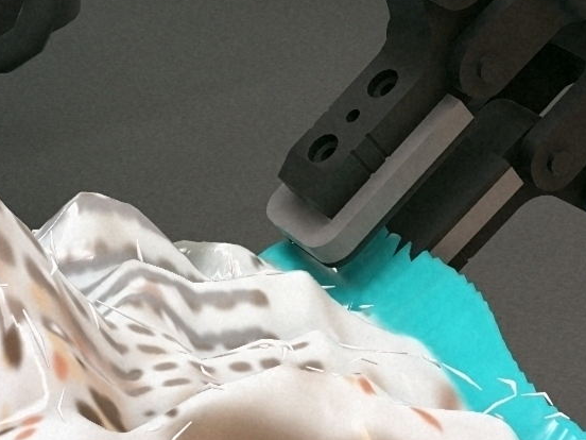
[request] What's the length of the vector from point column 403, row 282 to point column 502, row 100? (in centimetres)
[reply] 4.6 centimetres.
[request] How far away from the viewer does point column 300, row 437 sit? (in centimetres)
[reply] 29.7 centimetres.
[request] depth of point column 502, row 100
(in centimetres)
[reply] 41.8 centimetres.
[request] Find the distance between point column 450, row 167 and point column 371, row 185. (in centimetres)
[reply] 2.5 centimetres.
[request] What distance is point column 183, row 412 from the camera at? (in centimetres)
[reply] 28.9 centimetres.
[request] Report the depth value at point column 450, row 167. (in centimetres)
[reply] 40.9 centimetres.
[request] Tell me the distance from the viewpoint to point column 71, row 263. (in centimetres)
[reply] 33.9 centimetres.
